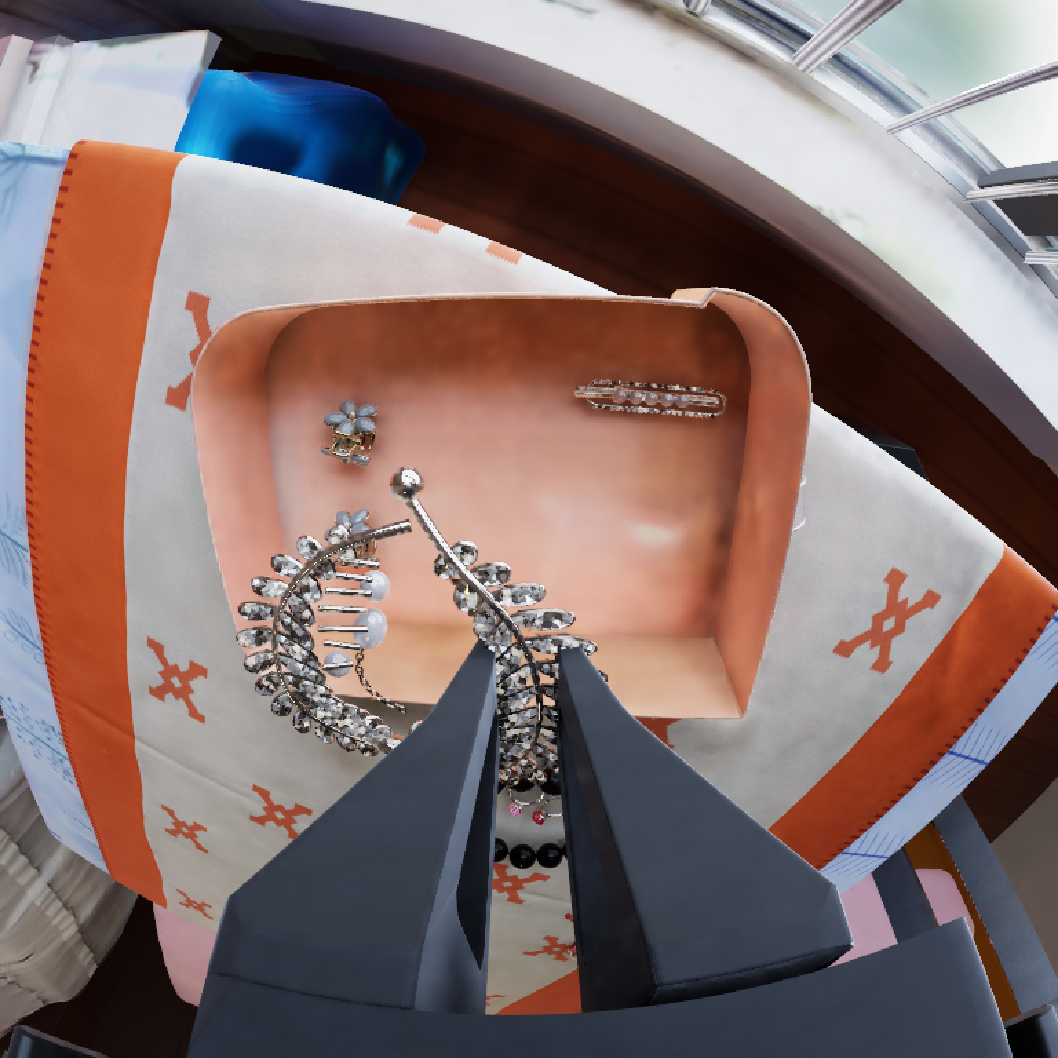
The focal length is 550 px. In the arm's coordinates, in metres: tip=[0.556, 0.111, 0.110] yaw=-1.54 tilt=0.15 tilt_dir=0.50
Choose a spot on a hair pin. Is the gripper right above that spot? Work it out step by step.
Hair pin: pixel (653, 398)
Where the gripper would land: (541, 498)
Offset right in the picture: about 0.036 m
Offset up in the picture: about 0.038 m
Picture right, in the arm's axes = (cos(yaw), sin(yaw)) = (cos(-1.54), sin(-1.54)) = (0.031, -1.000)
Picture up, in the arm's axes = (-sin(yaw), cos(yaw)) = (1.000, 0.031)
Move = offset right * picture right + offset up * picture up = 0.036 * (0.031, -1.000) + 0.038 * (1.000, 0.031) = (0.039, -0.035) m
Target = tip + move = (0.556, 0.111) + (0.039, -0.035) = (0.595, 0.076) m
Distance to move = sqrt(0.039^2 + (-0.035)^2) = 0.052 m
Lined up (within 0.02 m)? 0.052 >= 0.02, so no
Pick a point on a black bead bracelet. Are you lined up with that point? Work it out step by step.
Black bead bracelet: pixel (551, 854)
Where the gripper would land: (541, 498)
Offset right in the picture: about 0.006 m
Offset up in the picture: about -0.204 m
Picture right, in the arm's axes = (cos(yaw), sin(yaw)) = (cos(-1.54), sin(-1.54)) = (0.031, -1.000)
Picture up, in the arm's axes = (-sin(yaw), cos(yaw)) = (1.000, 0.031)
Move = offset right * picture right + offset up * picture up = 0.006 * (0.031, -1.000) + (-0.204) * (1.000, 0.031) = (-0.204, -0.012) m
Target = tip + move = (0.556, 0.111) + (-0.204, -0.012) = (0.352, 0.099) m
Distance to move = sqrt((-0.204)^2 + (-0.012)^2) = 0.204 m
Lined up (within 0.02 m)? 0.204 >= 0.02, so no
